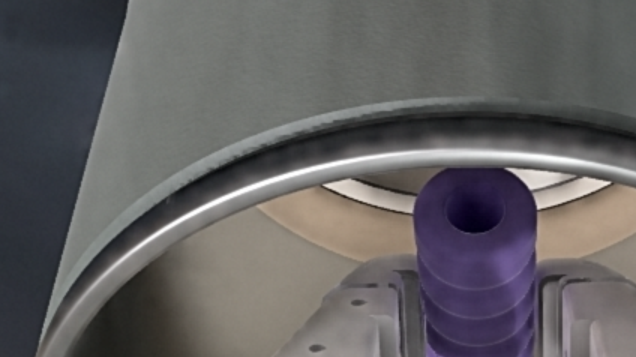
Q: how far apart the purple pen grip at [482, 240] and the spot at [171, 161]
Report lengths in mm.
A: roughly 35 millimeters
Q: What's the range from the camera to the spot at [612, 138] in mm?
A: roughly 130 millimeters
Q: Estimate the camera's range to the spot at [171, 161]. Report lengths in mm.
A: roughly 143 millimeters
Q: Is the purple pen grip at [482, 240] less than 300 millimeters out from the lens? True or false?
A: true
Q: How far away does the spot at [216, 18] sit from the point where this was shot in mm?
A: roughly 156 millimeters
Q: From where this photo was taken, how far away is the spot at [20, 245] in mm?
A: roughly 272 millimeters
